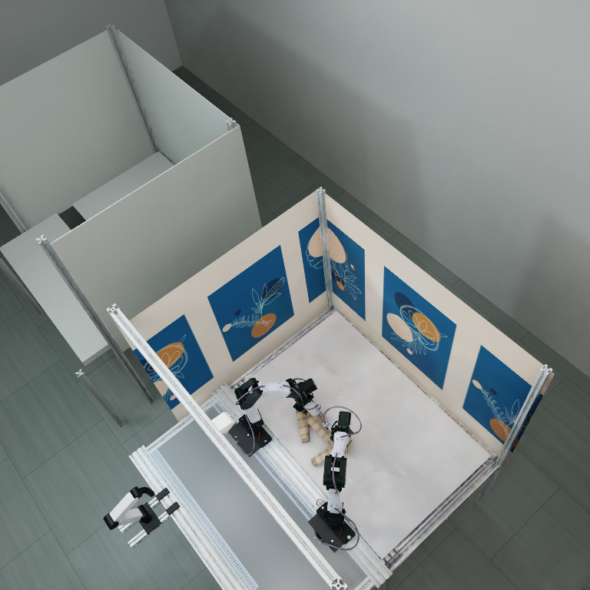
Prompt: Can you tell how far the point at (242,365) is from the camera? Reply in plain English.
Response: The distance from the camera to the point at (242,365) is 336 cm.

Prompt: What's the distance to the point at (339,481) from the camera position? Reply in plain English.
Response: The camera is separated from the point at (339,481) by 260 cm.

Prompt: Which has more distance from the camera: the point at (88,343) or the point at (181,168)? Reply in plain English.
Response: Between the point at (181,168) and the point at (88,343), the more distant from the lens is the point at (88,343).

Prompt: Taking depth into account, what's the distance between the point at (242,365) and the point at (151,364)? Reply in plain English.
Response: distance from the point at (242,365) to the point at (151,364) is roughly 109 cm

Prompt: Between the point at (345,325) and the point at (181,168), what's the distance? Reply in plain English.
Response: The distance of the point at (345,325) from the point at (181,168) is about 122 cm.

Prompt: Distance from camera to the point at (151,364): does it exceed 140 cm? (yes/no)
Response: yes

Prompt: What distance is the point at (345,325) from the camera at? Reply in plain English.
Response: Measured from the camera, the point at (345,325) is 347 cm away.

